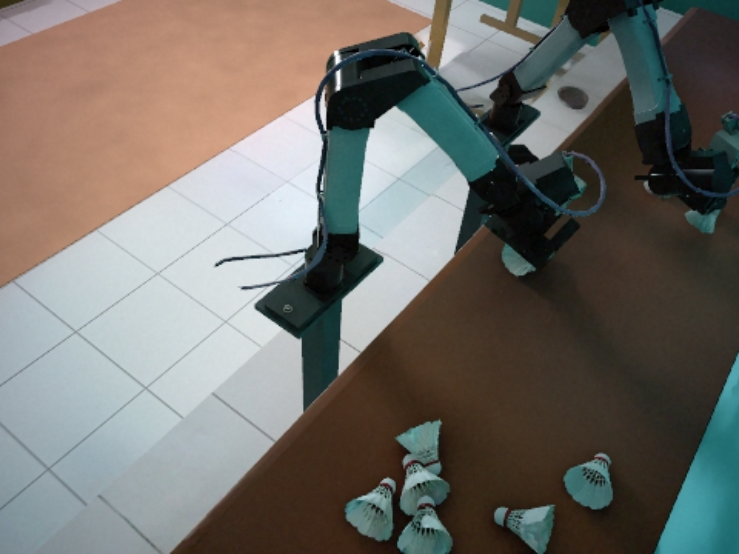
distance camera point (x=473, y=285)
1.127 metres
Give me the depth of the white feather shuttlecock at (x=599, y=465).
0.867 metres
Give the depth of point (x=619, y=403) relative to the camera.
0.983 metres
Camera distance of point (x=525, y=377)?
1.004 metres
